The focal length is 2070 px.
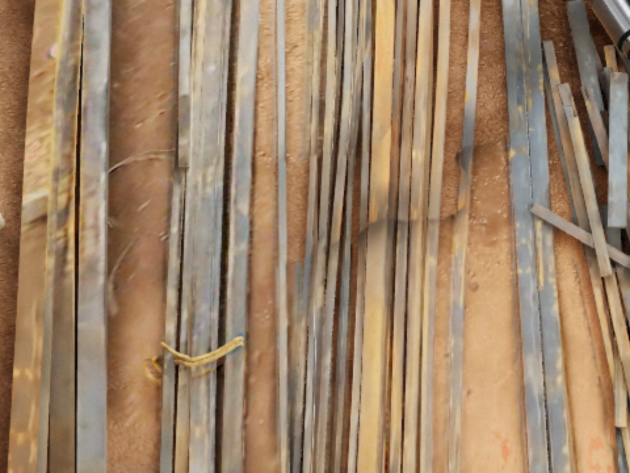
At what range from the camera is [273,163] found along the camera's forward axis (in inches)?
141.63

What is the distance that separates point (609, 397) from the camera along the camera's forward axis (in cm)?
344.5

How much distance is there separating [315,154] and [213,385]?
45.4cm

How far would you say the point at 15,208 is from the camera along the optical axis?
11.616 feet

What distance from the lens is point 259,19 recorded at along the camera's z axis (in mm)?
3704

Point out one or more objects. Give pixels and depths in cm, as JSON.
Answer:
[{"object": "narrow bar", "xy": [582, 157], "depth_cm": 358.8}]

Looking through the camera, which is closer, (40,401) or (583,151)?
(40,401)

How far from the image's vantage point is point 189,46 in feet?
12.003

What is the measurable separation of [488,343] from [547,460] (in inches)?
8.91

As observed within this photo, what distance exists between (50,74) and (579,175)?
93.1 centimetres

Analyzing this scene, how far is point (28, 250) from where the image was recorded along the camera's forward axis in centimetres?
345.6

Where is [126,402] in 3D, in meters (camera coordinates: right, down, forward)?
(-0.311, 0.274, 3.418)

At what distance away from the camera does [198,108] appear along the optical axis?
3618mm

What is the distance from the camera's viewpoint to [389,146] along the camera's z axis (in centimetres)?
358.7

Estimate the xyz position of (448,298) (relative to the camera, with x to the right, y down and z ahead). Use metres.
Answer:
(0.226, 0.106, 3.511)

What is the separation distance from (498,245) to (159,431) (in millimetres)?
663
